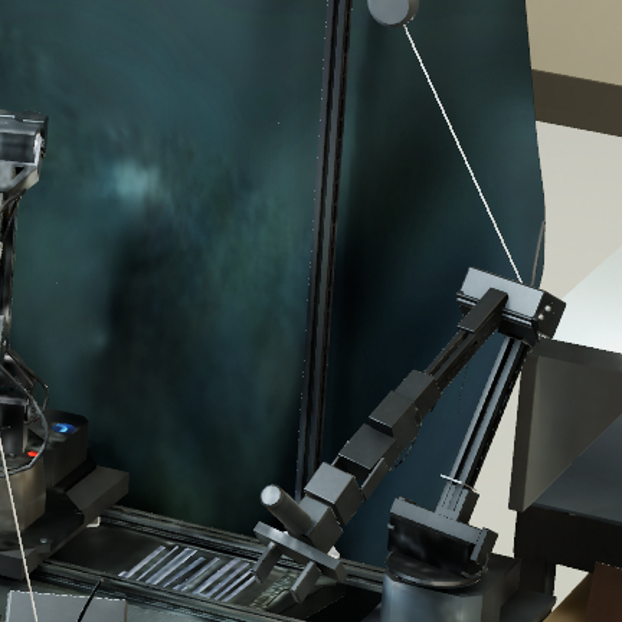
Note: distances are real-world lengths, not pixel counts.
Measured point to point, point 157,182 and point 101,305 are 0.17 m apart.
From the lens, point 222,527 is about 4.81 m away.
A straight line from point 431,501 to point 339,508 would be 0.42 m long.
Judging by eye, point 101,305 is 4.79 m from the camera.
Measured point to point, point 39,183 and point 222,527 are 0.42 m apart.
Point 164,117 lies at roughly 4.65 m from the camera.
